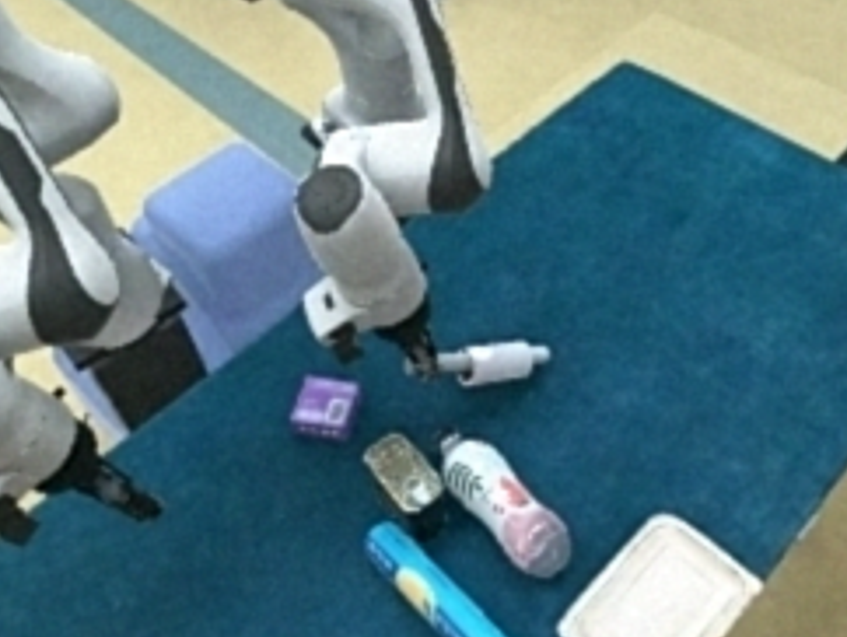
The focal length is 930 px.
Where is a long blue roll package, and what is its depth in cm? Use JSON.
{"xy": [393, 551], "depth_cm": 104.2}
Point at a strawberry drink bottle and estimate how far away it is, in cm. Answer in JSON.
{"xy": [474, 460], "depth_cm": 108.3}
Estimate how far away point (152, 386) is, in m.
1.380
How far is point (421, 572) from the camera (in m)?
1.024
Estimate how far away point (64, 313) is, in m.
0.773
